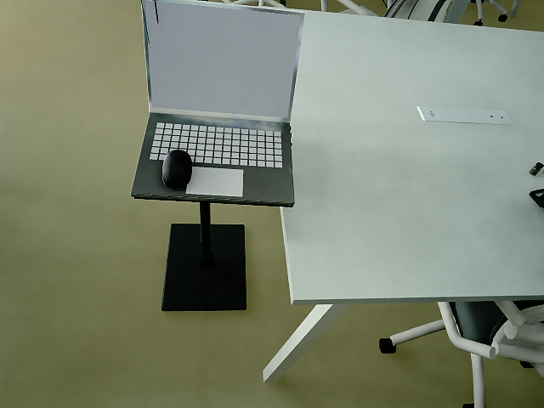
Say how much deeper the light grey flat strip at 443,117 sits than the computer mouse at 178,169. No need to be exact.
44 centimetres
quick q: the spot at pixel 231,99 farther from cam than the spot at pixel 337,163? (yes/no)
no
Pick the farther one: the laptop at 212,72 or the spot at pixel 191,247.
the spot at pixel 191,247
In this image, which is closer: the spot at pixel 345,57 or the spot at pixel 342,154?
the spot at pixel 342,154
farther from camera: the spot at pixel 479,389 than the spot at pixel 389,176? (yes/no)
yes
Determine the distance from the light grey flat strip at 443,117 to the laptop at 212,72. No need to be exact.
74 centimetres
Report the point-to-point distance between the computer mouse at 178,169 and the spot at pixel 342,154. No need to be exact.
47 centimetres
